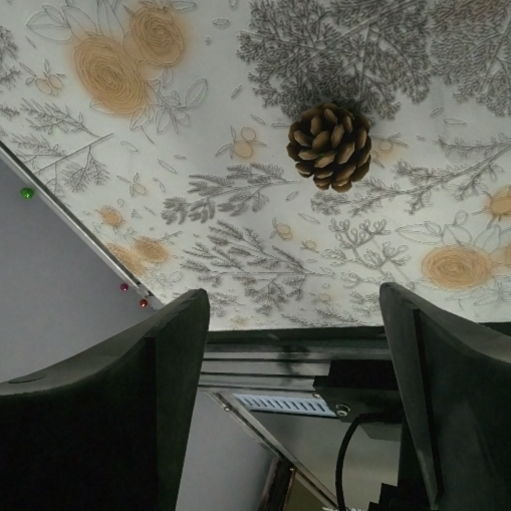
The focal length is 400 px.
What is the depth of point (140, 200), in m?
0.274
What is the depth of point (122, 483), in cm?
8.3
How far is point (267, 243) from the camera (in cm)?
27.0
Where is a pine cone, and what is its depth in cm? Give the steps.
Position in the image: (339, 134)
Edges: (323, 190), (336, 105)
Span in the image = sqrt((336 - 323)^2 + (190 - 105)^2) = 86 px
Physical span: about 3.9 cm
Distance from the camera = focal length * physical span / span in the image = 400 * 3.9 / 86 = 18.1 cm
